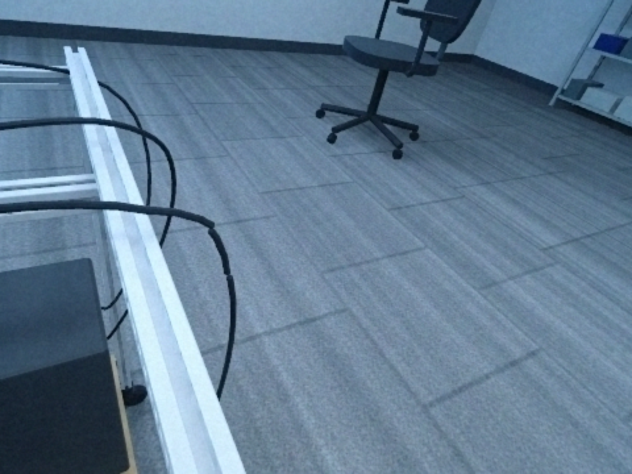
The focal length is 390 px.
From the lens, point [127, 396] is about 30.6 inches away.
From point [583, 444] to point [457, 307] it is 17.8 inches.
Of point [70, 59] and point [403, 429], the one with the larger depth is point [403, 429].
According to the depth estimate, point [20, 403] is 15.0 inches from the camera.
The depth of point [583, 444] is 39.4 inches.
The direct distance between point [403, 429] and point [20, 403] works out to 31.0 inches.
